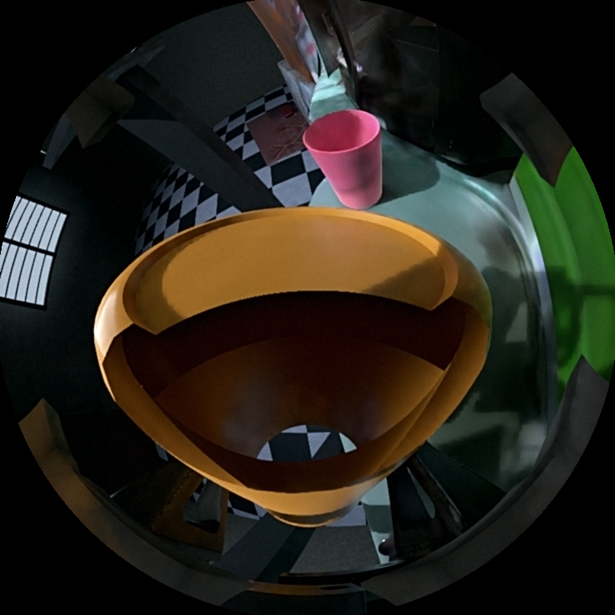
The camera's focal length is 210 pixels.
Which is closer to the camera if you compare the spot at pixel (351, 439) and the spot at pixel (198, 269)?
Answer: The spot at pixel (198, 269)
Report the depth value at the plain pink cup at (347, 135). Measure in cm.
Answer: Around 18.9 cm
Which is further into the scene, the spot at pixel (304, 423) or the tall orange yellow cup at (238, 314)?
Answer: The spot at pixel (304, 423)
The spot at pixel (221, 143): less than 10 cm from camera?
Answer: No
distance camera the spot at pixel (367, 424)
Measure in cm.
Answer: Around 8.5 cm
Depth-wise, the spot at pixel (278, 184) or the spot at pixel (188, 130): which comes first?
Answer: The spot at pixel (188, 130)
If you stretched a string from the plain pink cup at (347, 135) straight to the tall orange yellow cup at (238, 314), how long would it be in cm?
Answer: Around 26.5 cm
Compute the norm of the vector from the spot at pixel (278, 184) to the spot at pixel (351, 439). Measure in cm.
Answer: Around 161.8 cm
